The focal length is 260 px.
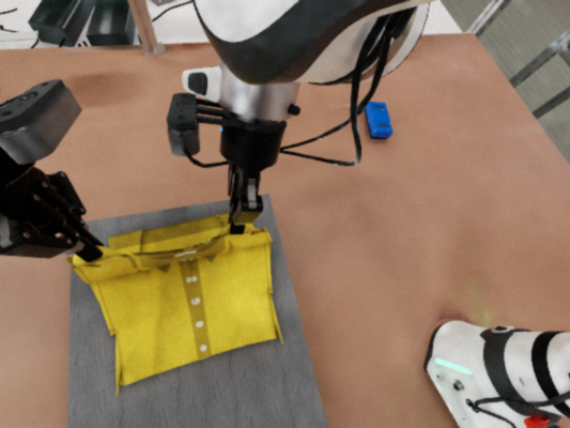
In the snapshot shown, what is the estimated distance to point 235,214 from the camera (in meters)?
0.336

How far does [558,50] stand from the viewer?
3.974ft

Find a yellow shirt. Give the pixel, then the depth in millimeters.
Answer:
(220, 286), 444 millimeters

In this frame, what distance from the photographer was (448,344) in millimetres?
535

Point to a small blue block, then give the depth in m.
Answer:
(381, 128), 0.734 m

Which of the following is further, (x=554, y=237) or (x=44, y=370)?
(x=554, y=237)

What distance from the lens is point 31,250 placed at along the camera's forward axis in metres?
0.243

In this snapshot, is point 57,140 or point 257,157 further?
point 257,157

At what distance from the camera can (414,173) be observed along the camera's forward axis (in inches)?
29.39

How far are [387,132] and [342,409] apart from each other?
0.663 metres

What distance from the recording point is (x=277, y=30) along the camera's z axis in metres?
0.122

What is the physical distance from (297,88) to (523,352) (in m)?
0.505

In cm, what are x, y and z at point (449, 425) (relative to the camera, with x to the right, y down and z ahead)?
(32.2, 41.5, 52.7)

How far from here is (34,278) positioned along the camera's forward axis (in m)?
0.482

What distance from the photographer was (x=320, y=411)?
0.415 metres

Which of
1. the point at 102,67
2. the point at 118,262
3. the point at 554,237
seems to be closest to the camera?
the point at 118,262

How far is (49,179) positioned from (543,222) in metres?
1.109

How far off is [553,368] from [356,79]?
476 mm

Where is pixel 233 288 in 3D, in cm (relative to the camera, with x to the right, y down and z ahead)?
(-8.9, 12.8, 44.7)
